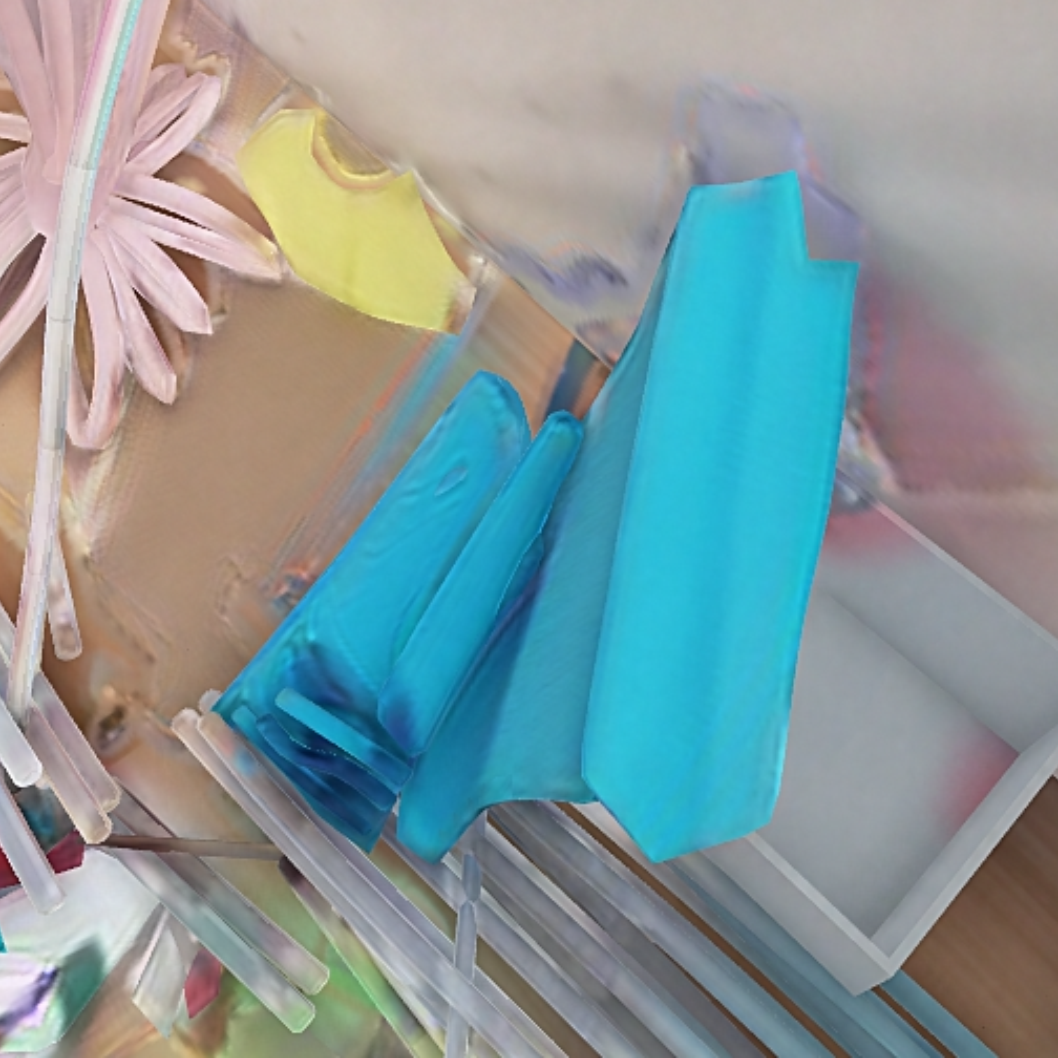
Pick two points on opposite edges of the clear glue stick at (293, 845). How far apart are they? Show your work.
True span ≈ 8.6 cm
Opposite edges: (178, 713), (422, 994)
Span in pixels = √((422 - 178)² + (994 - 713)²) = 372 px
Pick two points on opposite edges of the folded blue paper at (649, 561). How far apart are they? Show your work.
True span ≈ 15.5 cm
Opposite edges: (418, 856), (854, 301)
Span in pixels = √((854 - 418)² + (856 - 301)²) = 706 px
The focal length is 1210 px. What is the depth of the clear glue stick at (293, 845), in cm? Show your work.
Depth = focal length × true span / span in pixels = 1210 × 8.6 / 372 = 28.0 cm
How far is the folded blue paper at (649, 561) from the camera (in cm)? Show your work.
Depth = focal length × true span / span in pixels = 1210 × 15.5 / 706 = 26.6 cm
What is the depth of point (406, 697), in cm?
26.6
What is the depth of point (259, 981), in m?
0.273
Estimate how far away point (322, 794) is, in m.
0.278
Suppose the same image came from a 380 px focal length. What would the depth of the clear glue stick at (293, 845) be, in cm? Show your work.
Depth = focal length × true span / span in pixels = 380 × 8.6 / 372 = 8.8 cm
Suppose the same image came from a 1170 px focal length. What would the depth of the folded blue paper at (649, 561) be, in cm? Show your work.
Depth = focal length × true span / span in pixels = 1170 × 15.5 / 706 = 25.7 cm
